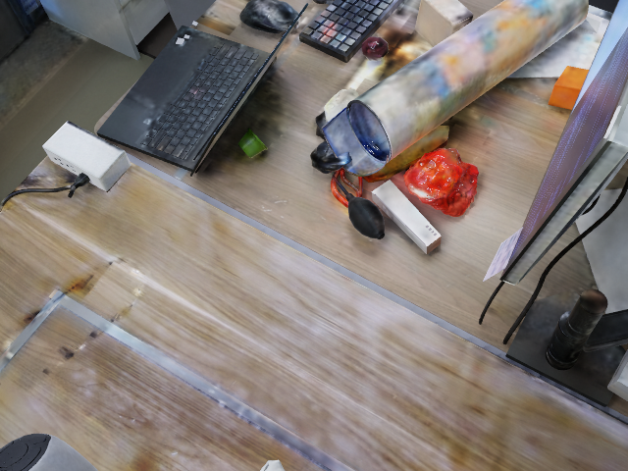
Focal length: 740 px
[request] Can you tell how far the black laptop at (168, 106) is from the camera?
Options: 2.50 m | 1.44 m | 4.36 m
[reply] 1.44 m
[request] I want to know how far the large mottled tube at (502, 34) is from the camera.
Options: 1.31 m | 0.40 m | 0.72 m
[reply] 1.31 m
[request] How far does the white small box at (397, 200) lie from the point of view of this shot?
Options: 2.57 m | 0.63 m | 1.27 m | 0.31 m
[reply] 1.27 m
